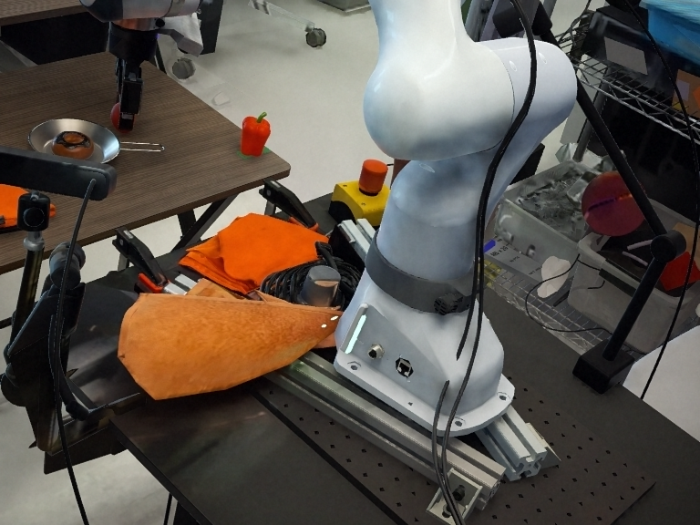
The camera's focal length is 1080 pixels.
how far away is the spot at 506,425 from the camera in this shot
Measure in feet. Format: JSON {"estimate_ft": 4.1}
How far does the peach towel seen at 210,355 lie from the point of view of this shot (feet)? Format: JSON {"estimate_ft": 4.0}
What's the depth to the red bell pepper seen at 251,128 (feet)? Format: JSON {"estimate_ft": 5.7}
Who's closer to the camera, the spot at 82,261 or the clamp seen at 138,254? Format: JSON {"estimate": "spot at 82,261"}
